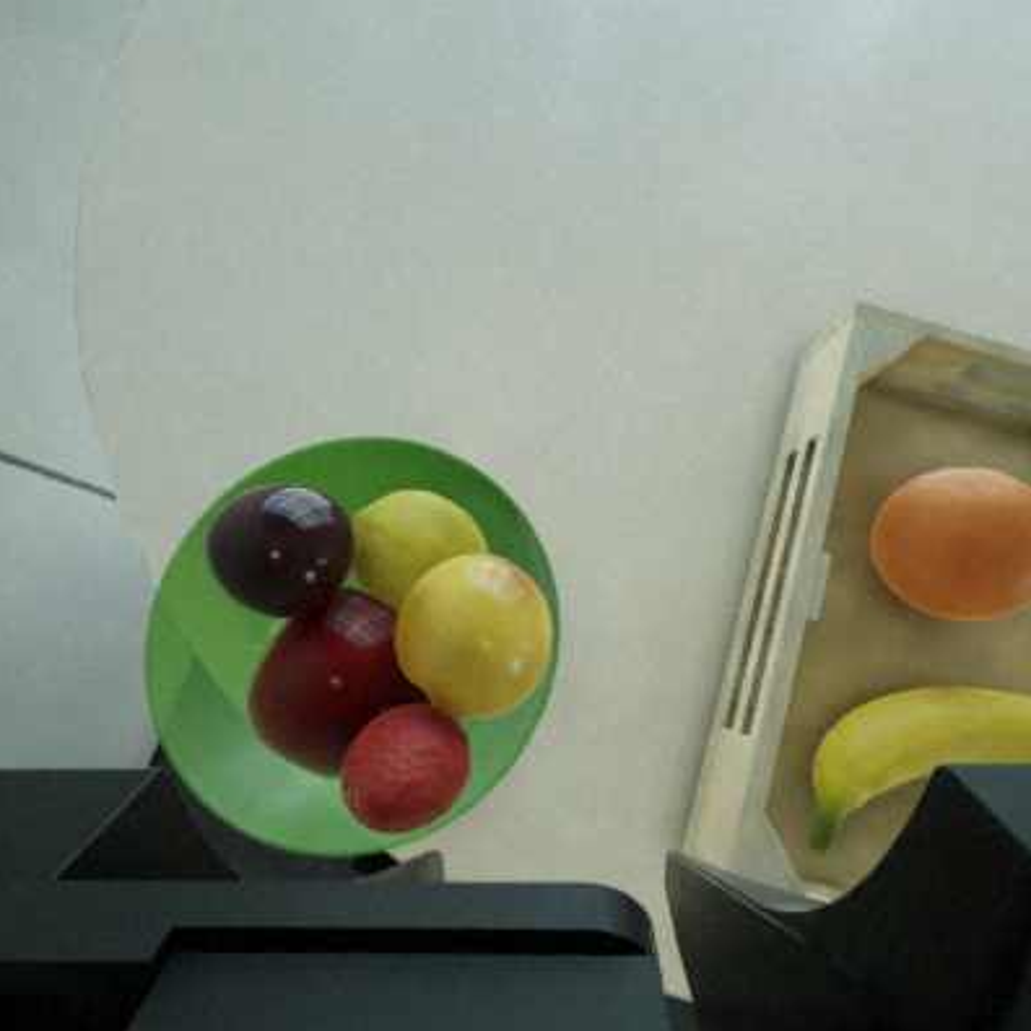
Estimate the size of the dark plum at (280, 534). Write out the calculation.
True size: about 5.0 cm
Opposite edges: (280, 483), (280, 618)
Size in pixels = 618 - 483 = 135 px
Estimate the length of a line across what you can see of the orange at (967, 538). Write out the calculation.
True size: about 6.8 cm
Opposite edges: (967, 468), (967, 620)
Size in pixels = 620 - 468 = 152 px
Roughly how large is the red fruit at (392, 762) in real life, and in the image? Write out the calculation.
True size: about 4.1 cm
Opposite edges: (352, 742), (459, 796)
Size in pixels = sqrt((459 - 352)^2 + (796 - 742)^2) = 120 px
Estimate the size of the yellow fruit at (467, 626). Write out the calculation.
True size: about 5.7 cm
Opposite edges: (419, 579), (532, 691)
Size in pixels = sqrt((532 - 419)^2 + (691 - 579)^2) = 159 px
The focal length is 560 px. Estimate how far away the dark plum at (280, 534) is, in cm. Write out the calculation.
Distance from the camera = focal length * true size / size in pixels = 560 * 5.0 / 135 = 20.7 cm
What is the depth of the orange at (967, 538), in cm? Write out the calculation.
Distance from the camera = focal length * true size / size in pixels = 560 * 6.8 / 152 = 25.1 cm
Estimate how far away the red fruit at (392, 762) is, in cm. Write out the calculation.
Distance from the camera = focal length * true size / size in pixels = 560 * 4.1 / 120 = 19.1 cm
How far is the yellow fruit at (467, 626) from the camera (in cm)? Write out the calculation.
Distance from the camera = focal length * true size / size in pixels = 560 * 5.7 / 159 = 20.1 cm
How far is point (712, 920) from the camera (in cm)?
10.3
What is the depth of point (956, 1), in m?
0.381
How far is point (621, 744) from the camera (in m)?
0.286
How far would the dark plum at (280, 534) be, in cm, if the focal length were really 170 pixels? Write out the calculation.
Distance from the camera = focal length * true size / size in pixels = 170 * 5.0 / 135 = 6.3 cm
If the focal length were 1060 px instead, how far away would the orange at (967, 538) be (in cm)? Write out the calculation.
Distance from the camera = focal length * true size / size in pixels = 1060 * 6.8 / 152 = 47.4 cm
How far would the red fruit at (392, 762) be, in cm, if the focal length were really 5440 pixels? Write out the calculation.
Distance from the camera = focal length * true size / size in pixels = 5440 * 4.1 / 120 = 185.9 cm
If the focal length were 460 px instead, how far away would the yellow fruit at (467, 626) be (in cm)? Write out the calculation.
Distance from the camera = focal length * true size / size in pixels = 460 * 5.7 / 159 = 16.5 cm
